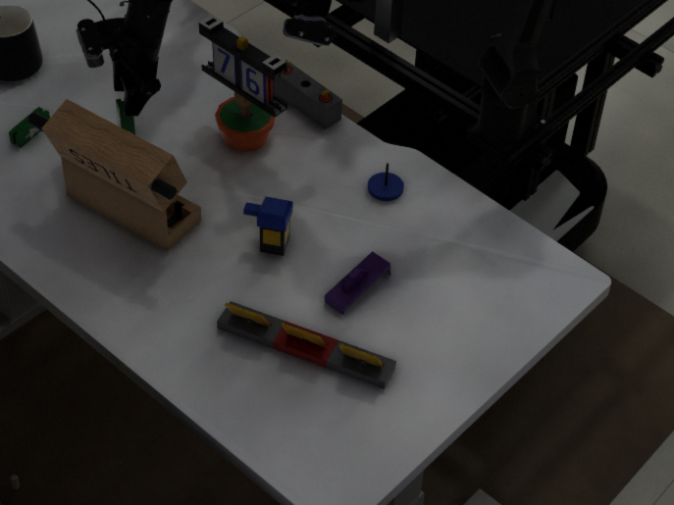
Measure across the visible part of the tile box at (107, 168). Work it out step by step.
Real size ≈ 25.0 cm
Edges: (45, 134), (201, 220)
Size in pixels = √((201 - 45)² + (220 - 134)²) = 178 px
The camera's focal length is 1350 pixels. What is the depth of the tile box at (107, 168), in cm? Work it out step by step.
Distance = focal length × real size / size in pixels = 1350 × 25.0 / 178 = 189.6 cm
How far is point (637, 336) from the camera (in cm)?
286.4
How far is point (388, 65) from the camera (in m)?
2.317
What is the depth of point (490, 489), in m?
2.555
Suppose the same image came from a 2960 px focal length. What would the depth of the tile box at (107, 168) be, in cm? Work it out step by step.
Distance = focal length × real size / size in pixels = 2960 × 25.0 / 178 = 415.7 cm
